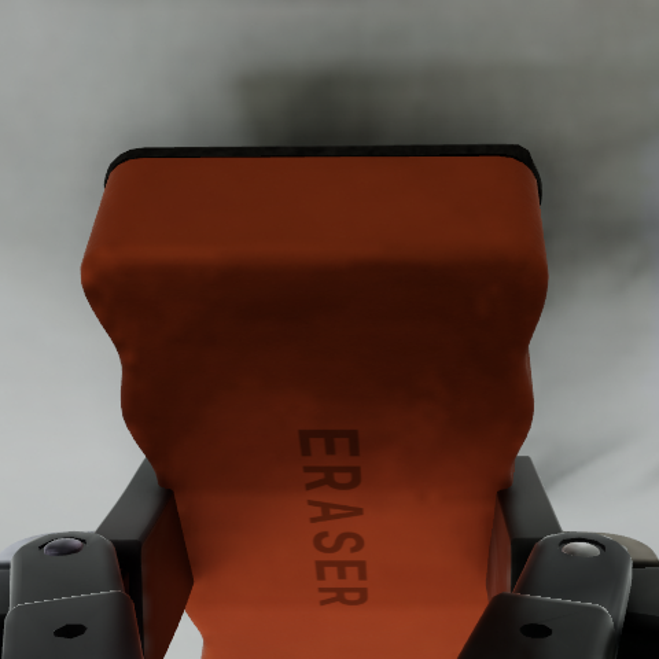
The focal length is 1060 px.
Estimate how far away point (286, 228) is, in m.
0.123
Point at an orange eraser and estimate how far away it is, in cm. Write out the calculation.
Position in the image: (391, 398)
Opposite edges: (121, 401), (533, 401)
Apparent size = 533 - 121 = 412 px
True size ≈ 5.4 cm
Depth = focal length · true size / apparent size = 1060 · 5.4 / 412 = 13.9 cm
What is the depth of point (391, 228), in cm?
12.3
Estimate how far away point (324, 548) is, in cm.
16.3
